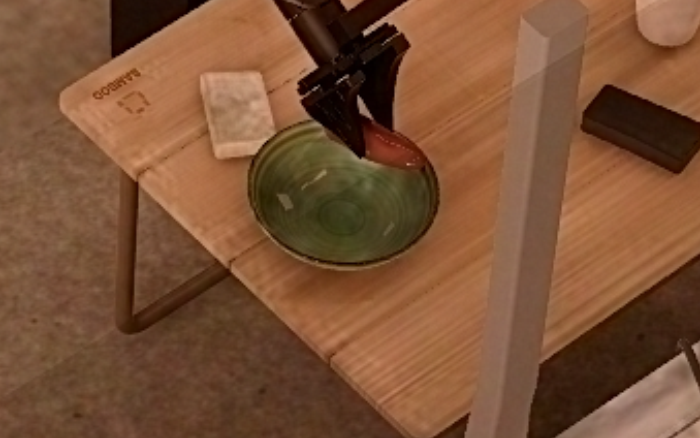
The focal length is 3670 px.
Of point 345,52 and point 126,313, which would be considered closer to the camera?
point 345,52

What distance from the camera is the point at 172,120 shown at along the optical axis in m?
3.91

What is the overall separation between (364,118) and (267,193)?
0.13m

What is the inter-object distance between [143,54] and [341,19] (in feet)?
1.34

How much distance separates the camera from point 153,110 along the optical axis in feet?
12.84

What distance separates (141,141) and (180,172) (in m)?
0.06

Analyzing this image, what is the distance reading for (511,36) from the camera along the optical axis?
4.00 m

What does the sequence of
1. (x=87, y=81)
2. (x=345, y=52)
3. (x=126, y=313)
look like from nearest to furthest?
(x=345, y=52)
(x=87, y=81)
(x=126, y=313)

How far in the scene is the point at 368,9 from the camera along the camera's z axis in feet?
11.93

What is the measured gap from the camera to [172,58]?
3.96m

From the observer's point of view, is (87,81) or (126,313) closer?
(87,81)

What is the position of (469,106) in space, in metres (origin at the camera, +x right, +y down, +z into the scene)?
(0.128, -0.121, 3.938)

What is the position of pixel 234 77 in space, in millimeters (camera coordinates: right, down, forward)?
(-123, -151, 3920)

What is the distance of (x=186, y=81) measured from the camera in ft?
12.94

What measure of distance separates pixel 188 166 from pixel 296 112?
0.451 ft

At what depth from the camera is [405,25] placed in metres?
4.01

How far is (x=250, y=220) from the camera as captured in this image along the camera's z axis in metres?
3.82

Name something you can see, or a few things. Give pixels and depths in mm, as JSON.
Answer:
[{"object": "white rectangular block", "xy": [236, 98], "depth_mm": 3901}]
